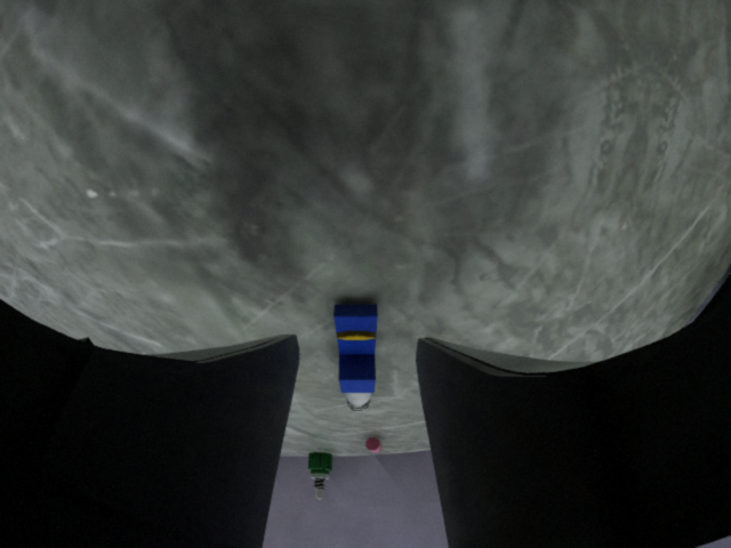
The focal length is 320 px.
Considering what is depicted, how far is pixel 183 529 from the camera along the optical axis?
1.21 inches

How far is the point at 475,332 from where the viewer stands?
141 millimetres

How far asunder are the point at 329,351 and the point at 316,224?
3.05 inches

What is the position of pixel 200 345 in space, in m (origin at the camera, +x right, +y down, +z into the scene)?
(-0.087, 0.038, 0.149)

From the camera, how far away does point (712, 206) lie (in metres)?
0.079

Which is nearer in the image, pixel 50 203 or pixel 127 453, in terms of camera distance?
pixel 127 453

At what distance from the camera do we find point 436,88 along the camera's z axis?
0.063m

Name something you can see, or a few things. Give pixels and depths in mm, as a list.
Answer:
- green fastener [321,464]: 344 mm

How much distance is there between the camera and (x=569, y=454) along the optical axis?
0.021 m

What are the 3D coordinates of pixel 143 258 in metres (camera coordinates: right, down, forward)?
(-0.086, -0.006, 0.101)

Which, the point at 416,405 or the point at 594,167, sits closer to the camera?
the point at 594,167

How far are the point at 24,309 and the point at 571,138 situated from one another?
1.049 ft

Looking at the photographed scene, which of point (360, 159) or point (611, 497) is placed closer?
point (611, 497)

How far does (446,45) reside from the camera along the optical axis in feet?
0.181

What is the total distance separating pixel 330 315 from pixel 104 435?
107 millimetres

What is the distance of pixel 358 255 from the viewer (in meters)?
0.103

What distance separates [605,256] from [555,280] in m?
0.025

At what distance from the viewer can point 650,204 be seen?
0.084 meters
